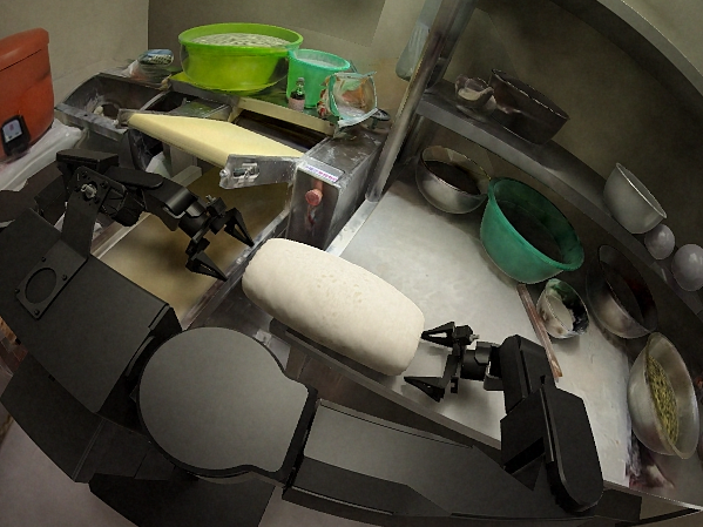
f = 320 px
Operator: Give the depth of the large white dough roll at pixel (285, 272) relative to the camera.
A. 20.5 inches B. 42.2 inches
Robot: A
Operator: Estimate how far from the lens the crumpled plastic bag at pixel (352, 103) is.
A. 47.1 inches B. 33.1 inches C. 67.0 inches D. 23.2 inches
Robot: B
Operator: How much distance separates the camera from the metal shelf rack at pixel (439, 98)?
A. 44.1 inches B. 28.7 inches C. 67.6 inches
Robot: B
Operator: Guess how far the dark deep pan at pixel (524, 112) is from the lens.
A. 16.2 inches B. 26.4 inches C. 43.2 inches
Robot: B
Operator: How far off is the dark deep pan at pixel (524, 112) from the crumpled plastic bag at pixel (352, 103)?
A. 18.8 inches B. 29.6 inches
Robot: A
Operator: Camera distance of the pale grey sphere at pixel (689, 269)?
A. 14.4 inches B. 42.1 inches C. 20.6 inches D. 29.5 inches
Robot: C
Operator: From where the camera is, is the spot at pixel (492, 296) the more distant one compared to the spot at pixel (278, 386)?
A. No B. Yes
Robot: B
